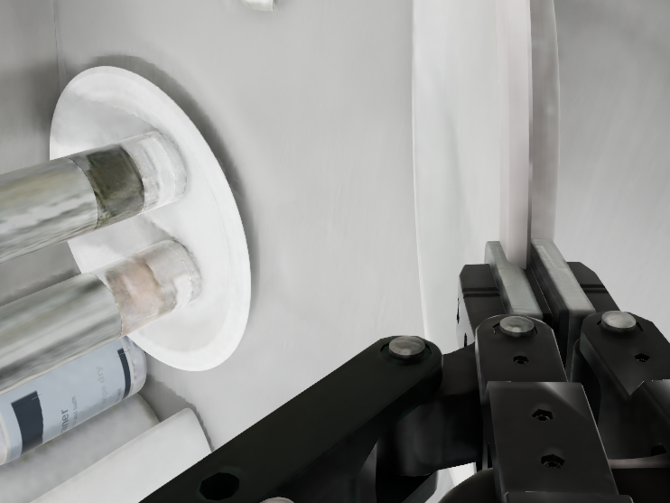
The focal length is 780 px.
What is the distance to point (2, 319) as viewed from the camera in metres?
0.477

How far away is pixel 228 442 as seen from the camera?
10.0cm

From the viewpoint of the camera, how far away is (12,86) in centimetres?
58.5

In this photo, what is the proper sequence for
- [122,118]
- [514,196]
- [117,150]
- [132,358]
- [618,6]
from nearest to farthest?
1. [514,196]
2. [618,6]
3. [117,150]
4. [122,118]
5. [132,358]

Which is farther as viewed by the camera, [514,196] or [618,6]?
[618,6]

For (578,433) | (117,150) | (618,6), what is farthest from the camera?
(117,150)

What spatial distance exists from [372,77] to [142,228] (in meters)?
0.266

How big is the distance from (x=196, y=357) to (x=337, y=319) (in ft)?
0.462

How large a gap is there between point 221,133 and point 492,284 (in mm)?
376

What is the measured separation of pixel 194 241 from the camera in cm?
56.1

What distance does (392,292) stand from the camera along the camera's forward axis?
1.476 feet

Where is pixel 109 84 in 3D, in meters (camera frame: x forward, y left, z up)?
(0.532, 0.151, 0.112)

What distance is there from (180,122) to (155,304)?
0.425ft

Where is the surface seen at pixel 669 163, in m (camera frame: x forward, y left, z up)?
(0.319, -0.137, 0.036)

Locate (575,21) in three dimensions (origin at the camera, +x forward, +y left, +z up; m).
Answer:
(0.325, -0.100, 0.095)

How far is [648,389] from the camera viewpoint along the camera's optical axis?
0.326ft

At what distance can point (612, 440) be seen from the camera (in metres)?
0.112

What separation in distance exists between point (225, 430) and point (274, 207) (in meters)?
0.224

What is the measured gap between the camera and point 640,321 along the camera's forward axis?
0.124m

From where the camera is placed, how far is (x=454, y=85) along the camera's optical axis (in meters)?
0.329

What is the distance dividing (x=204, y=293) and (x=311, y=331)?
0.341 feet

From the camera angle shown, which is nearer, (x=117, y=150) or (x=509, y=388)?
(x=509, y=388)

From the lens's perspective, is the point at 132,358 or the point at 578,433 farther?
the point at 132,358
